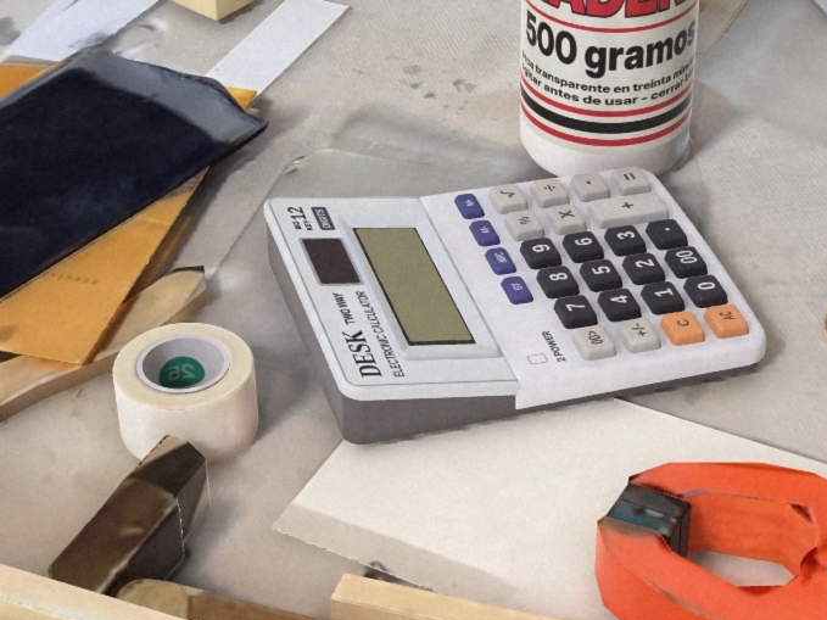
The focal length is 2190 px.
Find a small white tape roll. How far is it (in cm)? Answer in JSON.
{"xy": [189, 363], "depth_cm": 67.1}
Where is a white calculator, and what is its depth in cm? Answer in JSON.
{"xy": [418, 362], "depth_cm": 65.9}
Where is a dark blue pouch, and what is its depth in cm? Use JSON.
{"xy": [110, 118], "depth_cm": 78.7}
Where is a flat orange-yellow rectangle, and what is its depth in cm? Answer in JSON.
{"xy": [93, 285], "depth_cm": 71.2}
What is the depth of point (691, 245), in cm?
72.3
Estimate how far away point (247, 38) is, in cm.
85.0
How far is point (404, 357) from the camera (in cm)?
65.9
